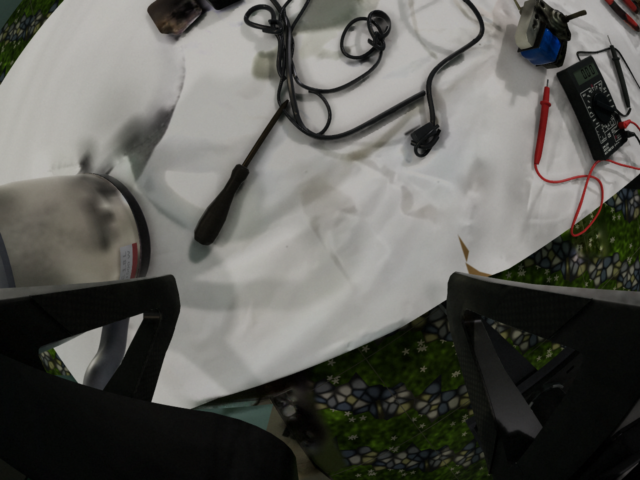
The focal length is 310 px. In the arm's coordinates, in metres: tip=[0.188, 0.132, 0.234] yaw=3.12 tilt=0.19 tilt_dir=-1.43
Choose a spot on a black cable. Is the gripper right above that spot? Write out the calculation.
Black cable: pixel (429, 131)
Where the gripper would land: (323, 222)
Gap right in the picture ≈ 0.100 m
Gap up in the picture ≈ 0.089 m
Picture right, in the arm's axes = (cos(yaw), sin(yaw)) = (cos(3.12), sin(3.12)) = (-1.000, 0.022)
Picture up, in the arm's axes = (-sin(yaw), cos(yaw)) = (-0.022, -1.000)
Move = gap right · picture right + gap up · picture up = 0.100 · (-1.000, 0.022) + 0.089 · (-0.022, -1.000) = (-0.102, -0.087) m
Target = tip + move = (0.188, 0.132) + (-0.102, -0.087) = (0.086, 0.045) m
Length of the move = √((-0.102)² + (-0.087)²) = 0.134 m
Lined up (within 0.02 m)? 0.134 ≥ 0.02, so no
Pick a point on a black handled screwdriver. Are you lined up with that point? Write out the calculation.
Black handled screwdriver: pixel (204, 234)
Where the gripper would land: (323, 222)
Gap right in the picture ≈ -0.114 m
Gap up in the picture ≈ -0.008 m
Picture right, in the arm's axes = (cos(yaw), sin(yaw)) = (cos(3.12), sin(3.12)) = (-1.000, 0.022)
Picture up, in the arm's axes = (-sin(yaw), cos(yaw)) = (-0.022, -1.000)
Move = gap right · picture right + gap up · picture up = -0.114 · (-1.000, 0.022) + (-0.008) · (-0.022, -1.000) = (0.114, 0.005) m
Target = tip + move = (0.188, 0.132) + (0.114, 0.005) = (0.302, 0.137) m
Length of the move = √(0.114² + 0.005²) = 0.114 m
Lined up (within 0.02 m)? 0.114 ≥ 0.02, so no
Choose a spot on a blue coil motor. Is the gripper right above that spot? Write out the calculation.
Blue coil motor: pixel (531, 42)
Where the gripper would land: (323, 222)
Gap right in the picture ≈ 0.221 m
Gap up in the picture ≈ 0.202 m
Picture right, in the arm's axes = (cos(yaw), sin(yaw)) = (cos(3.12), sin(3.12)) = (-1.000, 0.022)
Picture up, in the arm's axes = (-sin(yaw), cos(yaw)) = (-0.022, -1.000)
Move = gap right · picture right + gap up · picture up = 0.221 · (-1.000, 0.022) + 0.202 · (-0.022, -1.000) = (-0.225, -0.197) m
Target = tip + move = (0.188, 0.132) + (-0.225, -0.197) = (-0.037, -0.065) m
Length of the move = √((-0.225)² + (-0.197)²) = 0.299 m
Lined up (within 0.02 m)? 0.299 ≥ 0.02, so no
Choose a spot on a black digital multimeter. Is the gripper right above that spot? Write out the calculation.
Black digital multimeter: pixel (602, 130)
Where the gripper would land: (323, 222)
Gap right in the picture ≈ 0.338 m
Gap up in the picture ≈ 0.123 m
Picture right, in the arm's axes = (cos(yaw), sin(yaw)) = (cos(3.12), sin(3.12)) = (-1.000, 0.022)
Picture up, in the arm's axes = (-sin(yaw), cos(yaw)) = (-0.022, -1.000)
Move = gap right · picture right + gap up · picture up = 0.338 · (-1.000, 0.022) + 0.123 · (-0.022, -1.000) = (-0.341, -0.116) m
Target = tip + move = (0.188, 0.132) + (-0.341, -0.116) = (-0.153, 0.016) m
Length of the move = √((-0.341)² + (-0.116)²) = 0.360 m
Lined up (within 0.02 m)? 0.360 ≥ 0.02, so no
